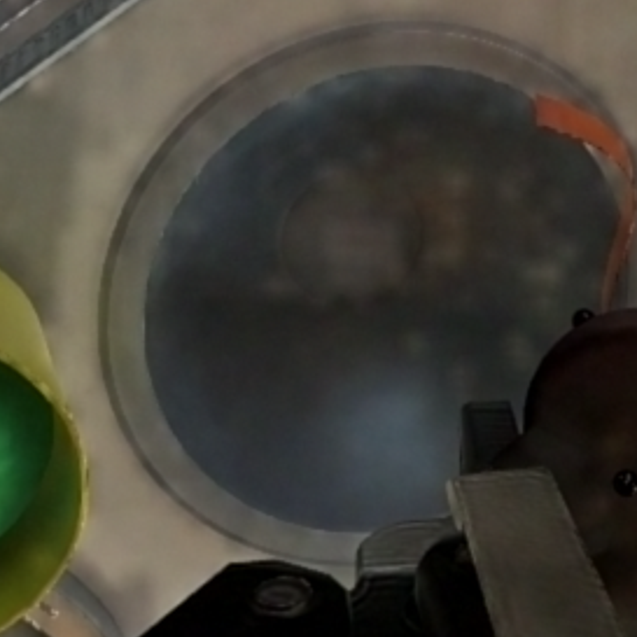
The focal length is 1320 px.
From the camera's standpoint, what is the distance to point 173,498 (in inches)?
15.33

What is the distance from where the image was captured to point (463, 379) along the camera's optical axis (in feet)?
1.45

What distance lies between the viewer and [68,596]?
38.2 centimetres

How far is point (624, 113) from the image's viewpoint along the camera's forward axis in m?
0.37

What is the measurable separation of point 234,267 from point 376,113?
0.07 meters

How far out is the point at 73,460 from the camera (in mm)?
298

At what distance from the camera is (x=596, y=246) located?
40.6 centimetres

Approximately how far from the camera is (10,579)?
308 millimetres

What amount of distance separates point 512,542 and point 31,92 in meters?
0.26

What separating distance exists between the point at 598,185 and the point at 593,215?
1.6 centimetres

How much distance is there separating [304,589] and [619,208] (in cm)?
28.2

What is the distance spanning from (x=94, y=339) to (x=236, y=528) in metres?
0.07

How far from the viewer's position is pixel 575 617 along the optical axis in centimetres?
10.0

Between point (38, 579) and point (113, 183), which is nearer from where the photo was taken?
point (38, 579)

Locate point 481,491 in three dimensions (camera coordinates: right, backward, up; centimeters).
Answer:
(1.5, -12.0, -1.5)

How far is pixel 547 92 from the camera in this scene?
364 mm

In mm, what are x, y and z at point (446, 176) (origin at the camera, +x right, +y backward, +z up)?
(42, -431, 47)

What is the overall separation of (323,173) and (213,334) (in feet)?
0.20

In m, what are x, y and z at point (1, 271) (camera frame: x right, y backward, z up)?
(-0.080, -0.347, 0.012)

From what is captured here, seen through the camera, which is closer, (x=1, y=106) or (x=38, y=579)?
(x=38, y=579)
